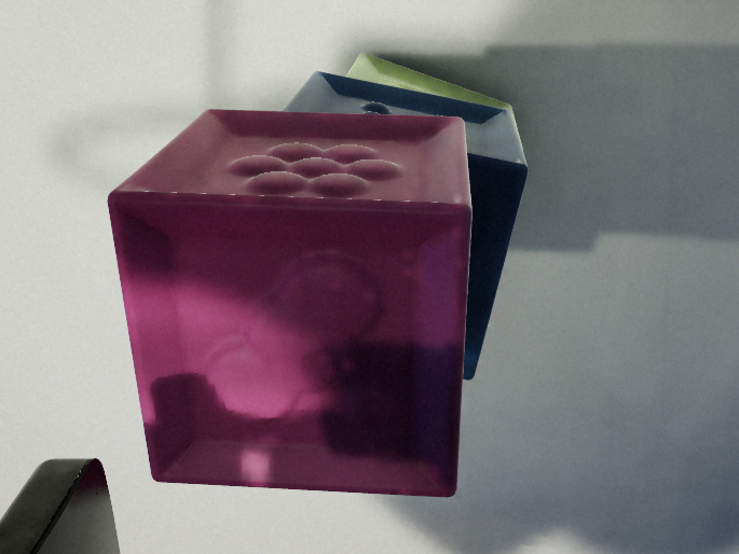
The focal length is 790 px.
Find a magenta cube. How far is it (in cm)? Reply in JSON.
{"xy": [352, 334], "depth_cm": 12.5}
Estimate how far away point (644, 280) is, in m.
0.292
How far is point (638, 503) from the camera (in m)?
0.340
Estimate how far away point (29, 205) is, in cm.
28.8
